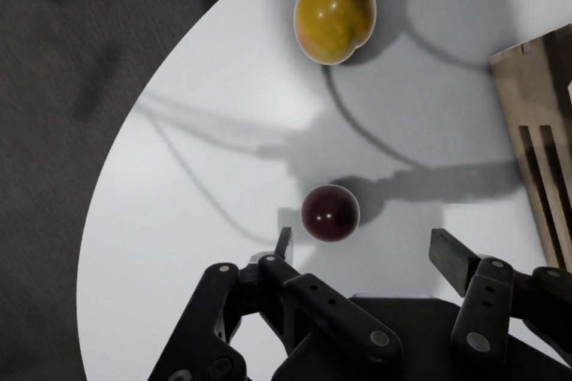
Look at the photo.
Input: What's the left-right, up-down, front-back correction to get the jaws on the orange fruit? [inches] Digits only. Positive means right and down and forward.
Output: (-0.5, -5.3, 1.3)
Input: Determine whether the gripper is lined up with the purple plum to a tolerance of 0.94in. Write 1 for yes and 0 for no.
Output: 1
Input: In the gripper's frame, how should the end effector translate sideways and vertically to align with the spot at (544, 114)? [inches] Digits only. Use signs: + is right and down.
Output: (5.6, -3.1)
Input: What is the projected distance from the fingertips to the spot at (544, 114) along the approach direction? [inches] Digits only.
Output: 1.6
